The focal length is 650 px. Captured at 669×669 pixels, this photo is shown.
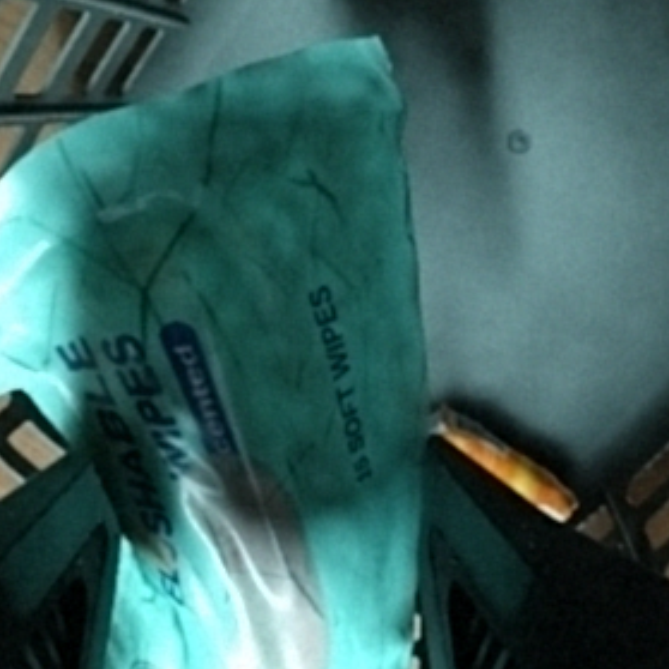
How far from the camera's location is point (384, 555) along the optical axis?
92mm

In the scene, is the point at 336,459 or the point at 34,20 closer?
the point at 336,459

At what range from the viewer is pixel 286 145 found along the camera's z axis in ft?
0.220

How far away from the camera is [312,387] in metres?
0.075

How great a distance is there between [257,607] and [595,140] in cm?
18.7

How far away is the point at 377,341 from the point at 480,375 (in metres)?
0.174

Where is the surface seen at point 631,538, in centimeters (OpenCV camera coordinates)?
(10.6, 7.4, 20.8)

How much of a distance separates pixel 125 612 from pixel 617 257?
19.7cm

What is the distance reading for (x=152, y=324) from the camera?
72 millimetres

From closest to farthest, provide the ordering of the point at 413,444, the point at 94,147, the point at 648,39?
the point at 94,147, the point at 413,444, the point at 648,39

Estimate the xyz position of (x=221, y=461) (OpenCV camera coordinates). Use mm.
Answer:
(-14, 16, 78)

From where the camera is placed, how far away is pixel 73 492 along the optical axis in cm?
7.3

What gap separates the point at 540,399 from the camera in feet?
0.797

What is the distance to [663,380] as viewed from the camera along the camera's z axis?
9.19 inches

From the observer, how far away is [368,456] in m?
0.081

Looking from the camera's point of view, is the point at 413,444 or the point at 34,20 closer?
the point at 413,444
